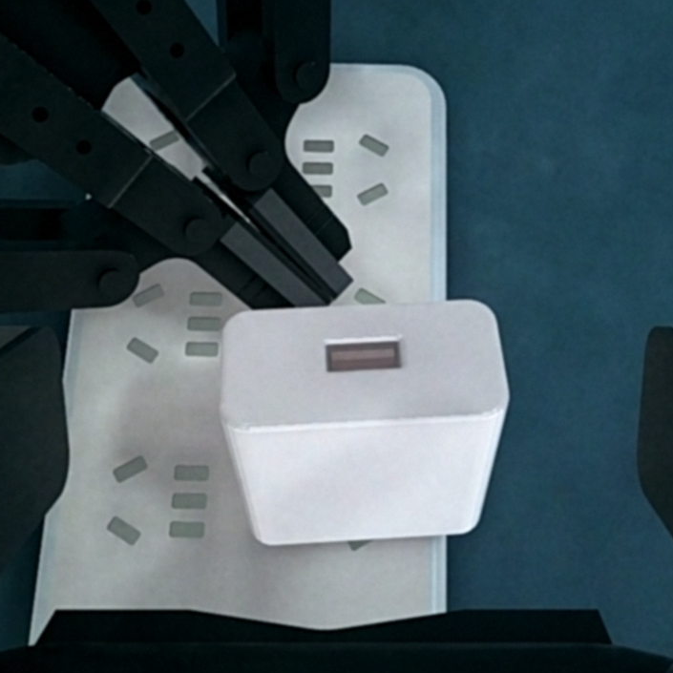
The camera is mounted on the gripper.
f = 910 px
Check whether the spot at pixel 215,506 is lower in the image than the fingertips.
Yes.

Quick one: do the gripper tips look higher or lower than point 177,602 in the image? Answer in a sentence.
In the image, the gripper tips appear higher than point 177,602.

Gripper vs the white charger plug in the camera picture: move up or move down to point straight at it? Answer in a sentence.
The gripper, to aim squarely at the white charger plug, must move in the image down.

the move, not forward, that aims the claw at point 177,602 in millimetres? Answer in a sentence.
To face point 177,602 head-on, the hand should translate 41 mm left and 72 mm down.

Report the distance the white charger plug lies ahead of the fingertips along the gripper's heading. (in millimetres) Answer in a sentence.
Along where the gripper points, the separation between its tips and the white charger plug is 43 mm.

